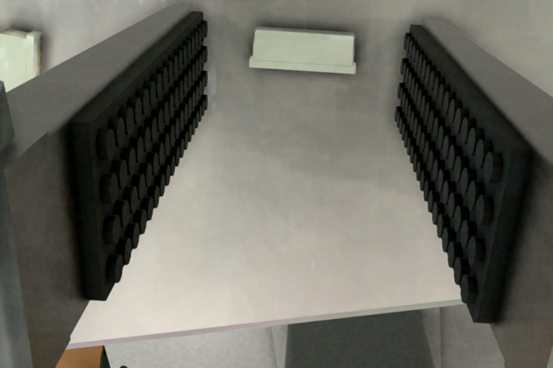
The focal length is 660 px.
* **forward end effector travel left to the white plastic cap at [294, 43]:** 0.008 meters.
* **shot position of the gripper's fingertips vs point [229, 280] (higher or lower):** Higher.
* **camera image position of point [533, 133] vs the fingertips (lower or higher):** Lower.
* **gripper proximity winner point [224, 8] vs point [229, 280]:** Point [224, 8].
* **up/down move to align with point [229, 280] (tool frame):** 0.057 meters down.
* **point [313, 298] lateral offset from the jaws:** 0.003 meters right.
